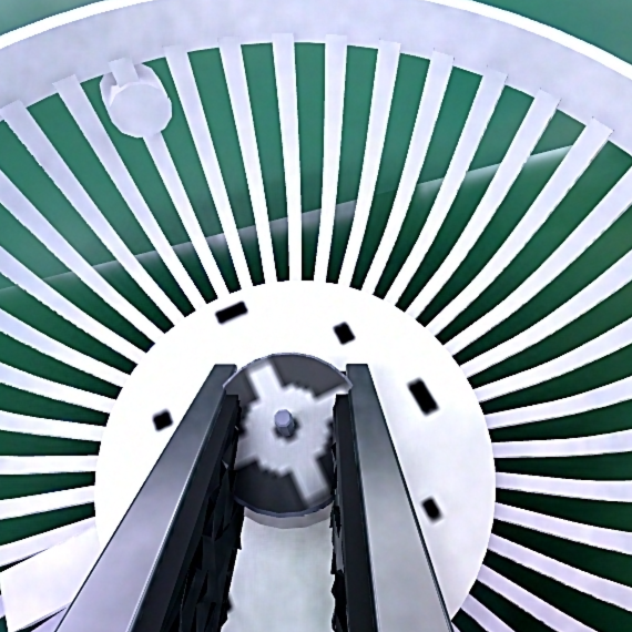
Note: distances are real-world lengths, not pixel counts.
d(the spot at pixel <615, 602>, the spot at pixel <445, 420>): 4.5 centimetres
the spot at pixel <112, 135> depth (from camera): 17.8 centimetres
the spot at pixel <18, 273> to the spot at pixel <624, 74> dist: 12.4 centimetres
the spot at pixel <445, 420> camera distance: 10.1 centimetres
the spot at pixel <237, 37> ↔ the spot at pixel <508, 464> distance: 12.4 centimetres
